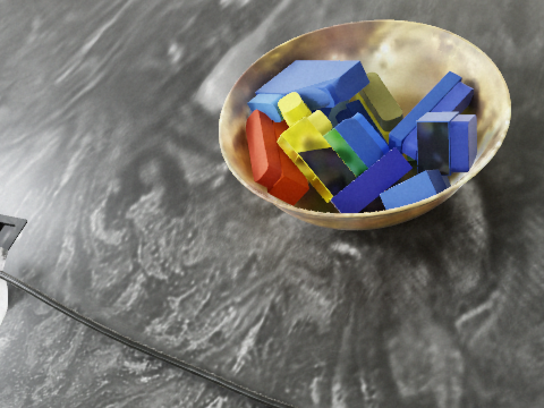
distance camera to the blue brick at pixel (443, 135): 122 cm
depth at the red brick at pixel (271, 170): 125 cm
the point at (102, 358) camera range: 119 cm
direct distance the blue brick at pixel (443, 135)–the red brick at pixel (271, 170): 20 cm
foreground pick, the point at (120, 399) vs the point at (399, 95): The point at (120, 399)
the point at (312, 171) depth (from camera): 125 cm
